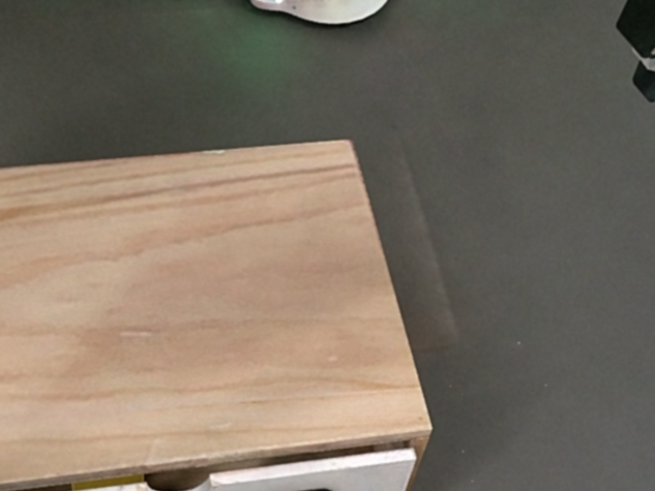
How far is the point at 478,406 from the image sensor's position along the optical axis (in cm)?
114.9

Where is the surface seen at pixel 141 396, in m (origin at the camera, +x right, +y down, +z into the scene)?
(-0.126, 0.102, 0.887)

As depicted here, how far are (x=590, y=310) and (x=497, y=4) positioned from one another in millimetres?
408

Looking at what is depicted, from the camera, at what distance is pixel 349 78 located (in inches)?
53.82

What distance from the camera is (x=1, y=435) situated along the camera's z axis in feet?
2.815

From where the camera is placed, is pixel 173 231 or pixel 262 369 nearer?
pixel 262 369

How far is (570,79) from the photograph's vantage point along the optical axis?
1.403m

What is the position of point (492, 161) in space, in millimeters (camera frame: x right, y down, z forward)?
(165, -84, 1320)

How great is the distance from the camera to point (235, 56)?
1.367m

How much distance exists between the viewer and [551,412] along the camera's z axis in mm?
1153

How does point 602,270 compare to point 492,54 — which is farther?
point 492,54

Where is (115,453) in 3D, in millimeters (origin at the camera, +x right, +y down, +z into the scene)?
(-139, 136, 860)

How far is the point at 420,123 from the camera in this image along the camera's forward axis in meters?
1.340

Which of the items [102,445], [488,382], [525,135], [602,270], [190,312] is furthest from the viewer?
[525,135]

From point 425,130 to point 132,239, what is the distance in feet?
1.502

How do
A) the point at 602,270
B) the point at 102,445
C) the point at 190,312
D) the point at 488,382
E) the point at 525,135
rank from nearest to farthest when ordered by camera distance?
the point at 102,445
the point at 190,312
the point at 488,382
the point at 602,270
the point at 525,135

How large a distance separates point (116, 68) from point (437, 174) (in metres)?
0.344

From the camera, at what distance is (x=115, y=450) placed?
0.861 meters

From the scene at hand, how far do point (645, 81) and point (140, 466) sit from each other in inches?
15.74

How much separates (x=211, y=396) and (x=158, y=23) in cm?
60.4

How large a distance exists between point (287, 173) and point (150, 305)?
0.529 ft

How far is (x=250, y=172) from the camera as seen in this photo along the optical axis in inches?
39.91
